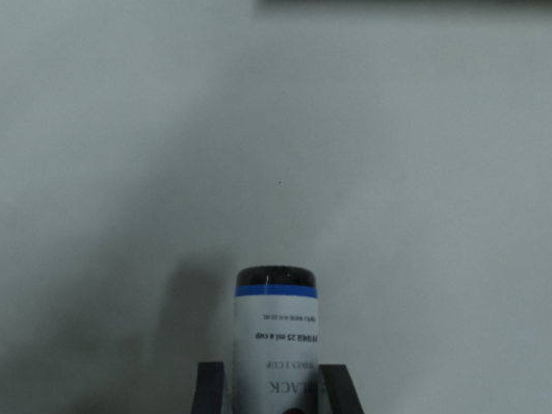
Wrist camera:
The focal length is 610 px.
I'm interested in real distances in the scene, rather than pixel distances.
[request] How far is the point at 508,259 located from the point at 260,368? Use a full sentence.
[reply] The vector from the point at 508,259 to the point at 260,368 has a length of 191 millimetres.
[request] How far is the point at 420,54 located from the point at 86,3? Use a full sentence.
[reply] The vector from the point at 420,54 to the point at 86,3 has a length of 131 millimetres.
[request] How far is the point at 387,309 located from the point at 250,71? Use a full sentence.
[reply] The vector from the point at 387,309 to the point at 250,71 has a length of 138 millimetres.
